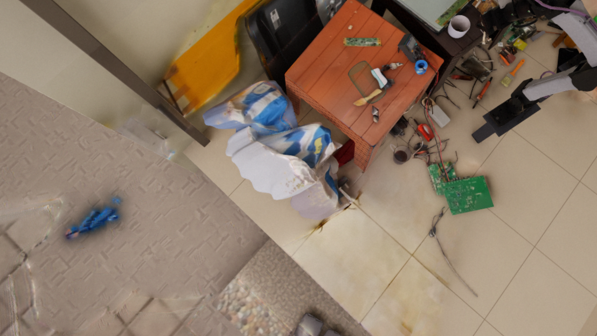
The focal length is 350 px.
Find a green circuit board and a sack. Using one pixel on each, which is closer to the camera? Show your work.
Green circuit board: at (469, 200), depth ≈ 158.9 cm
Sack: at (244, 110), depth ≈ 137.4 cm
Compare the depths: 137.4 < 158.9
Closer to the camera: sack
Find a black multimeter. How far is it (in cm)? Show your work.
Location: (409, 45)
Edge pixels: (401, 38), (417, 60)
Apparent size = √((417 - 401)² + (60 - 38)²) = 27 px
Real size ≈ 11.0 cm
Depth = focal length × real size / apparent size = 350 × 11.0 / 27 = 142.6 cm
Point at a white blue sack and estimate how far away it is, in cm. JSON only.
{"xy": [297, 155], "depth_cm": 136.9}
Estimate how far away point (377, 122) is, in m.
1.339
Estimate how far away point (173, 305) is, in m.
1.776
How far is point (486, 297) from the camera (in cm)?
152.6
